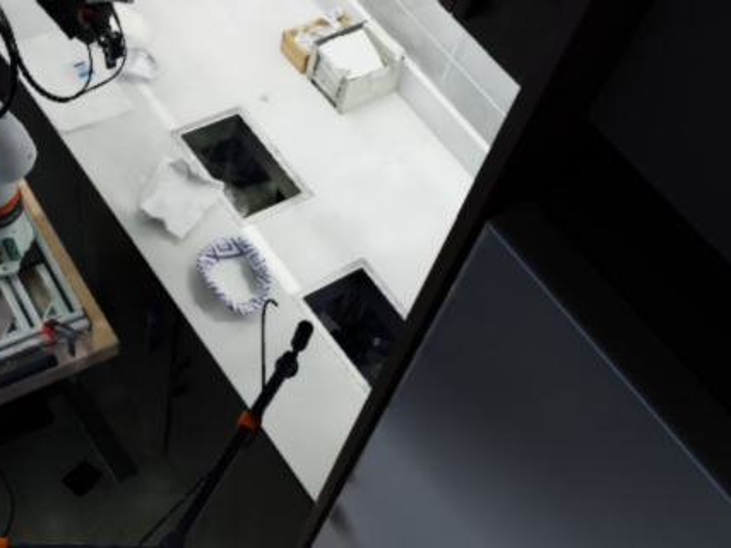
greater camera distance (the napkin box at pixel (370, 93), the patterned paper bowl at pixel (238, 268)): the napkin box
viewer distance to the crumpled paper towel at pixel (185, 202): 184 cm
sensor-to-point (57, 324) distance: 168 cm
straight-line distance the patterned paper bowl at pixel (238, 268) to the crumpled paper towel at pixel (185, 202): 18 cm
